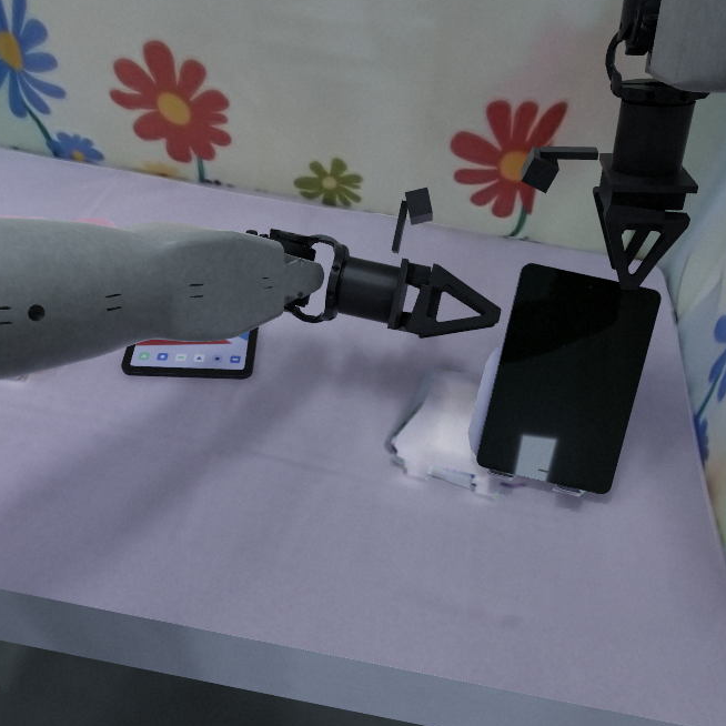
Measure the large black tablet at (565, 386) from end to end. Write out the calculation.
Actual size ≈ 20.6 cm
Endpoints: (543, 481), (592, 276)
Size in pixels = √((592 − 543)² + (481 − 276)²) = 211 px
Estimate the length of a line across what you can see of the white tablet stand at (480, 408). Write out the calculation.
Actual size ≈ 10.5 cm
Endpoints: (470, 449), (495, 347)
Size in pixels = √((495 − 470)² + (449 − 347)²) = 105 px
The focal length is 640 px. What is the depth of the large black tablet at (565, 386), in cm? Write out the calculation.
Depth = focal length × actual size ÷ size in pixels = 640 × 20.6 ÷ 211 = 62.5 cm
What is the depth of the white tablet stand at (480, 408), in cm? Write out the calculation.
Depth = focal length × actual size ÷ size in pixels = 640 × 10.5 ÷ 105 = 64.0 cm
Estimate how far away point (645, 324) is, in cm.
61.4
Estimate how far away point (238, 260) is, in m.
0.527
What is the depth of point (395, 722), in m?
1.175
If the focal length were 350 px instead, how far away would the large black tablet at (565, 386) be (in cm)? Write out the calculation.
Depth = focal length × actual size ÷ size in pixels = 350 × 20.6 ÷ 211 = 34.2 cm
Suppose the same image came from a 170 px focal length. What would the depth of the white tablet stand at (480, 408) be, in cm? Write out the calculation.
Depth = focal length × actual size ÷ size in pixels = 170 × 10.5 ÷ 105 = 17.0 cm
